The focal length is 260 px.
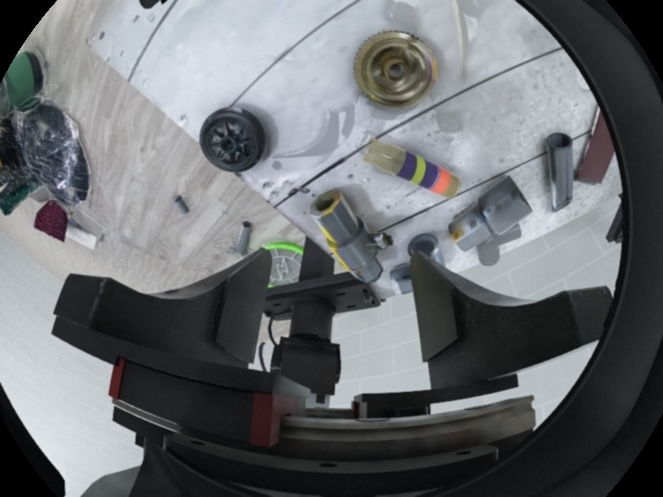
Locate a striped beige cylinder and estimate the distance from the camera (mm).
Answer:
(375, 155), 179 mm

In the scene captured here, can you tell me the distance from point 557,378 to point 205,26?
2.737 feet

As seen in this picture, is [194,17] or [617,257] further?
[617,257]

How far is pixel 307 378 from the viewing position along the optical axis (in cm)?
27.0

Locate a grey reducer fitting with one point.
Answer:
(472,225)

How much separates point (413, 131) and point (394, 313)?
818 millimetres

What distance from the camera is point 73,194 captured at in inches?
20.55

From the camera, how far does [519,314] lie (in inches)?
1.99

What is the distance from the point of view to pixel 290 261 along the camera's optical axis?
821mm

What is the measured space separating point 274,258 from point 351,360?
503mm

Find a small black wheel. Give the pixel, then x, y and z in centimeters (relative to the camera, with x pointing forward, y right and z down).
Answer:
[240, 143], at (18.1, -7.2, -8.3)

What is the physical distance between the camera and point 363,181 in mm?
222

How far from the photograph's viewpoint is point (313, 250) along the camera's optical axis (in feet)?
1.429

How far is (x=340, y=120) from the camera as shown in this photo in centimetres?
17.9

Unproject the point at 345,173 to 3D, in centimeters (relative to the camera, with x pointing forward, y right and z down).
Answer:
(21.8, 1.3, -6.6)

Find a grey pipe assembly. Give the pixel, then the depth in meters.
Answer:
(325, 213), 0.208 meters

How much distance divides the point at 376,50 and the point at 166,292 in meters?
0.171

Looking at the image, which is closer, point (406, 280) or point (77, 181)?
point (406, 280)

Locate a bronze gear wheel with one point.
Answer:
(396, 87)

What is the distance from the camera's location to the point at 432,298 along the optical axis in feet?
0.365

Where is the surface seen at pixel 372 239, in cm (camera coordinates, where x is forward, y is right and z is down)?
(23.3, 3.8, -0.8)

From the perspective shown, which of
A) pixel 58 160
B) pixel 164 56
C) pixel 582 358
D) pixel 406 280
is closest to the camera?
pixel 164 56
